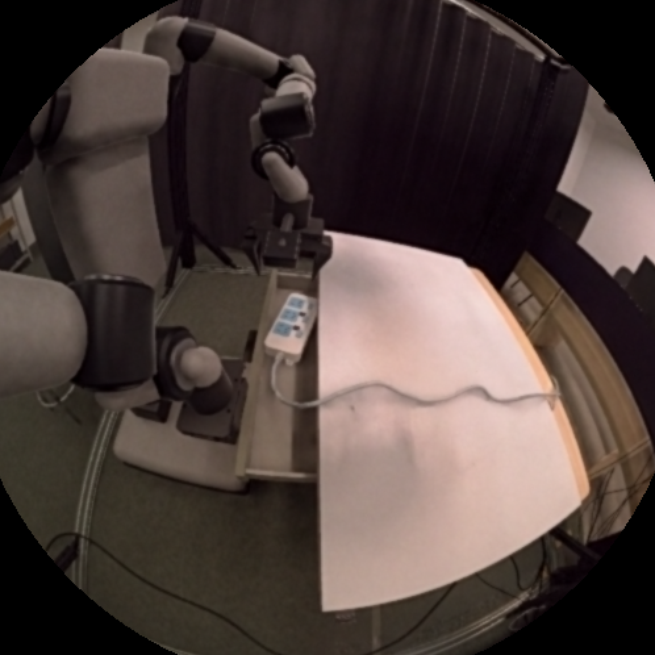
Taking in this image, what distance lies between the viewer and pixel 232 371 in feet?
0.909

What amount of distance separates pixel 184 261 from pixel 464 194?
1985 millimetres

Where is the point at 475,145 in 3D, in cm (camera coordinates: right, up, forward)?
(100.4, 123.2, 114.3)

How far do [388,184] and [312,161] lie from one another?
0.489 metres

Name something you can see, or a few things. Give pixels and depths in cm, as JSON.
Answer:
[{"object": "white power strip", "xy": [291, 343], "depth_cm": 45.1}]

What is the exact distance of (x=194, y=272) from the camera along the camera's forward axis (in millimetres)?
1463

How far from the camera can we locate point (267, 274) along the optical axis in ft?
5.044

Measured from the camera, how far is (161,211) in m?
1.375

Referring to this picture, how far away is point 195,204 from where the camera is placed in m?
1.427

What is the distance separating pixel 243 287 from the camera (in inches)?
56.53

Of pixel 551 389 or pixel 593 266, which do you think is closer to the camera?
pixel 551 389

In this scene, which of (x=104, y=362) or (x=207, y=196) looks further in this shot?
(x=207, y=196)

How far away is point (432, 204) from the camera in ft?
4.767

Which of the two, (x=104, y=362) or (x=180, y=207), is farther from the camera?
(x=180, y=207)

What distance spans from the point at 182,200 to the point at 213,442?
4.161 feet

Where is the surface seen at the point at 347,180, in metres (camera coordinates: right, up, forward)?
(0.127, 0.905, 1.342)

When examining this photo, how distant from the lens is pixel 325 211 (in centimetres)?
145.9

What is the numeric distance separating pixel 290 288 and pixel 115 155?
18.86 inches
